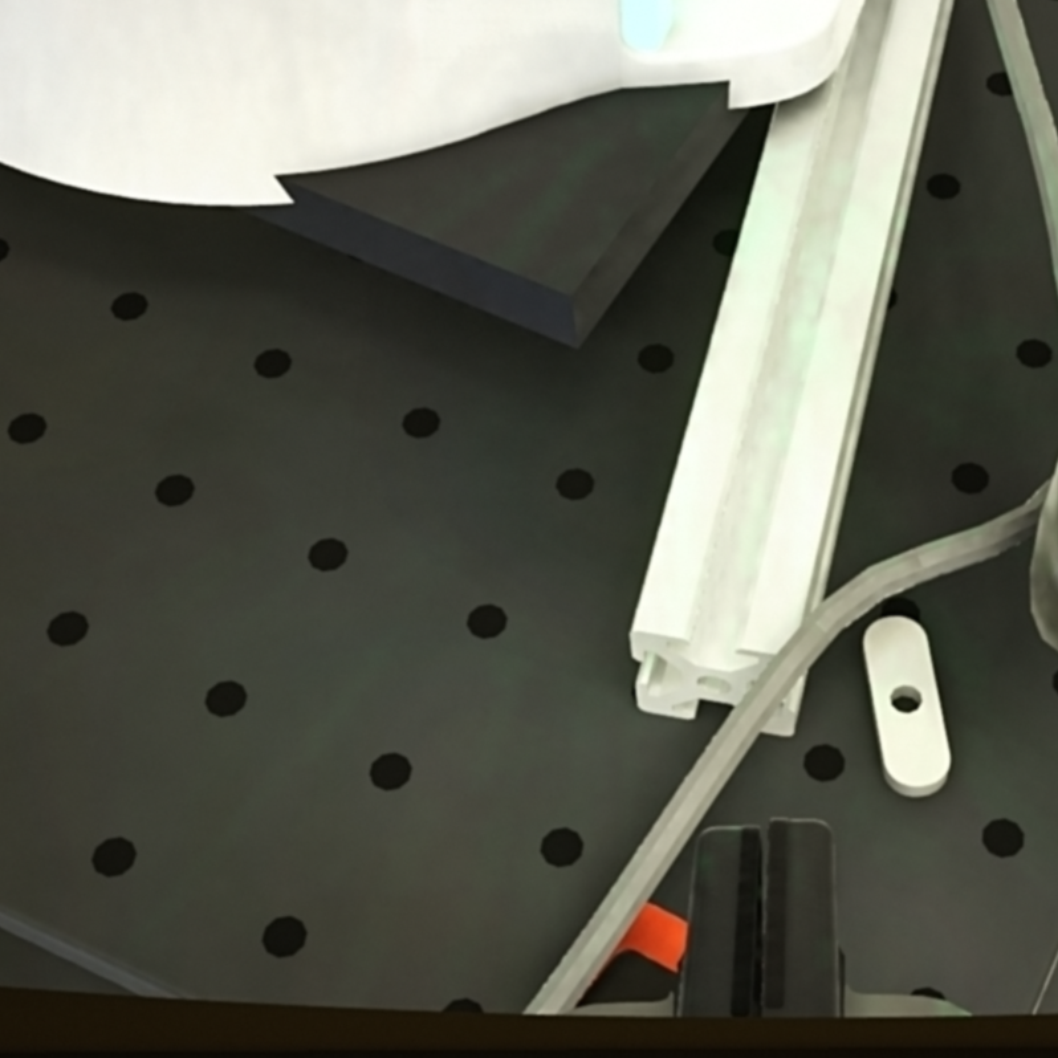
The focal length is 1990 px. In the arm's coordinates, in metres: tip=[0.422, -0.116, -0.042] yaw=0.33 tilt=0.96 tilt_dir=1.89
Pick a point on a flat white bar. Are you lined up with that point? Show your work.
Flat white bar: pixel (902, 748)
Where the gripper would land, going straight down: (765, 1031)
Gap right in the picture ≈ 0.018 m
Gap up in the picture ≈ 0.039 m
Picture right, in the arm's axes = (cos(yaw), sin(yaw)) = (cos(0.33), sin(0.33)) = (0.946, 0.324)
Picture up, in the arm's axes = (-sin(yaw), cos(yaw)) = (-0.324, 0.946)
Move = gap right × picture right + gap up × picture up = 0.018 × (0.946, 0.324) + 0.039 × (-0.324, 0.946) = (0.004, 0.043) m
Target = tip + move = (0.422, -0.116) + (0.004, 0.043) = (0.426, -0.073) m
Length of the move = √(0.004² + 0.043²) = 0.043 m
Lined up (within 0.02 m)? 0.043 ≥ 0.02, so no
